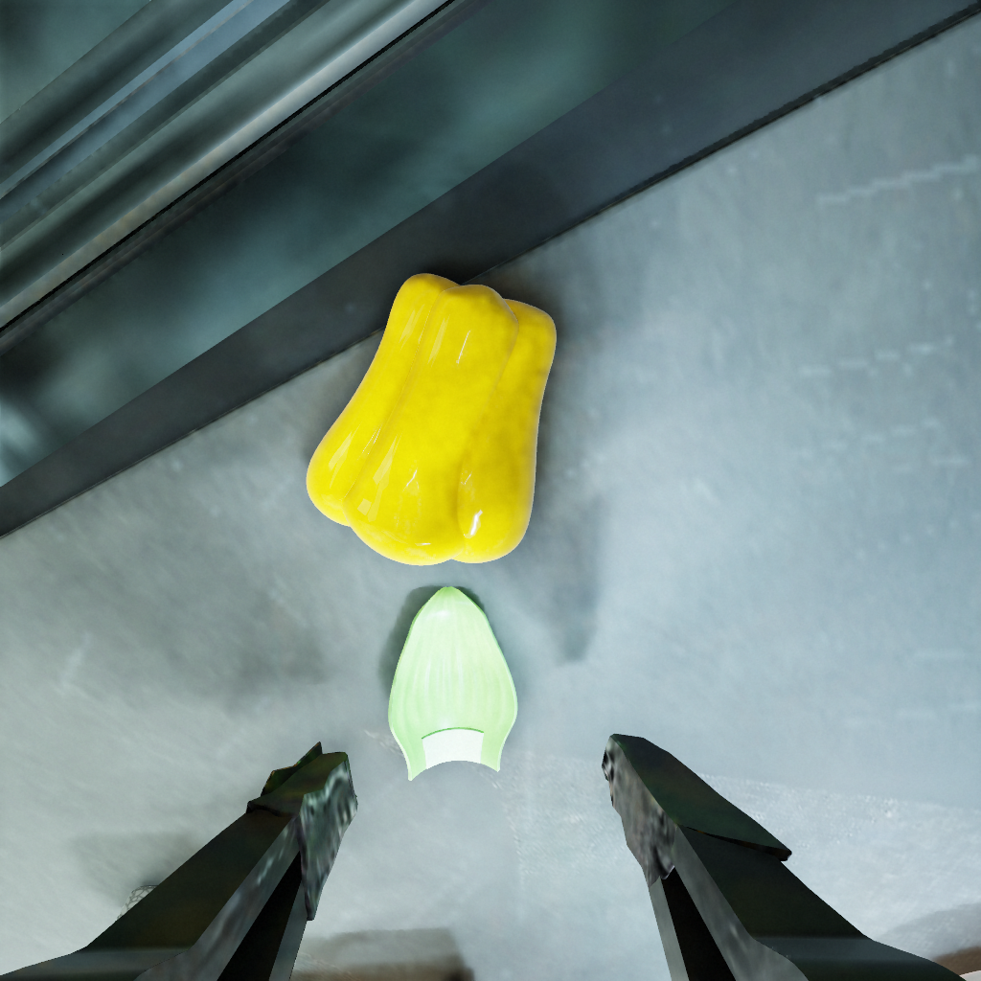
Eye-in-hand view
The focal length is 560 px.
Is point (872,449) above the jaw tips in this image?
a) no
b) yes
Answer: b
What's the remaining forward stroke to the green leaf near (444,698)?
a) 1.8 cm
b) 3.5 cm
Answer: a
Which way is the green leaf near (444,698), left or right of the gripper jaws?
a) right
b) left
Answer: b
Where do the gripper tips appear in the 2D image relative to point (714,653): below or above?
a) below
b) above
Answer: a
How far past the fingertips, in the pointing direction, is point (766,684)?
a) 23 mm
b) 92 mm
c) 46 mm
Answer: a
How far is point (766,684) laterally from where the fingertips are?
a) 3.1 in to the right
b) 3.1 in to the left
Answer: a
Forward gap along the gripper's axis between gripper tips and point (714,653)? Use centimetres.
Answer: 2.1 cm
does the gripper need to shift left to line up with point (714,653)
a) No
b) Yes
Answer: a
